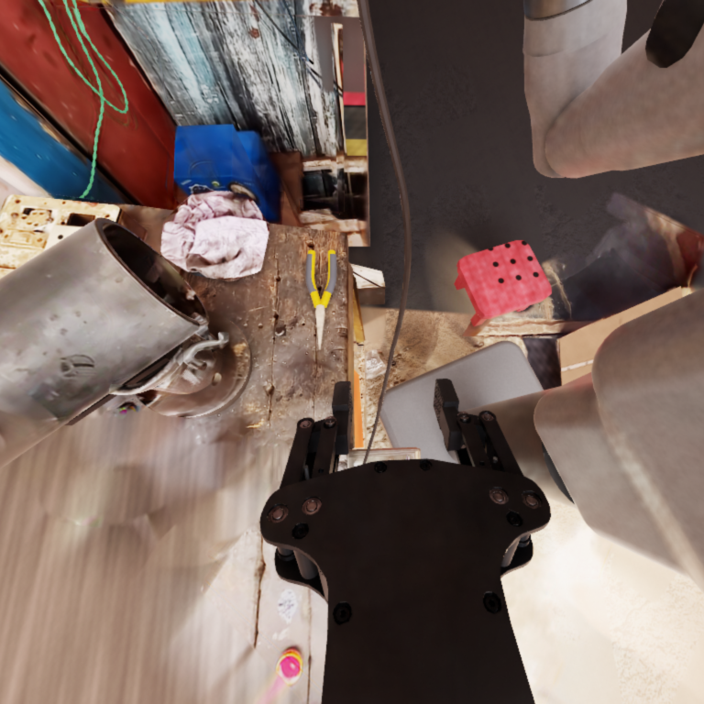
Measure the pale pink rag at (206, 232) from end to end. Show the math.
Physical size ≈ 16.0 cm
Edges: (163, 225), (266, 242)
Size in the image = √((266 − 163)² + (242 − 225)²) = 104 px
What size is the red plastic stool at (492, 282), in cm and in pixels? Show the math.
Physical size ≈ 30.6 cm
Edges: (466, 292), (540, 267)
Size in the image = √((540 − 466)² + (292 − 267)²) = 78 px
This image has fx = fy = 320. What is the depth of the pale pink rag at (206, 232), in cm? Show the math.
Depth = focal length × physical size ÷ size in the image = 320 × 16.0 ÷ 104 = 49.2 cm
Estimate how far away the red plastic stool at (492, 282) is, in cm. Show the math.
Depth = focal length × physical size ÷ size in the image = 320 × 30.6 ÷ 78 = 125.5 cm
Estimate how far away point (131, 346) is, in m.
0.253
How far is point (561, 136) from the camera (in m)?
0.337
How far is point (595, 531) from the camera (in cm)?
34.9
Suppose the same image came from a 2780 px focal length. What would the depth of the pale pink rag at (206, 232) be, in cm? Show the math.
Depth = focal length × physical size ÷ size in the image = 2780 × 16.0 ÷ 104 = 427.7 cm
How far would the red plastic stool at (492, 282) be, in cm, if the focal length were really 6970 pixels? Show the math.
Depth = focal length × physical size ÷ size in the image = 6970 × 30.6 ÷ 78 = 2734.4 cm
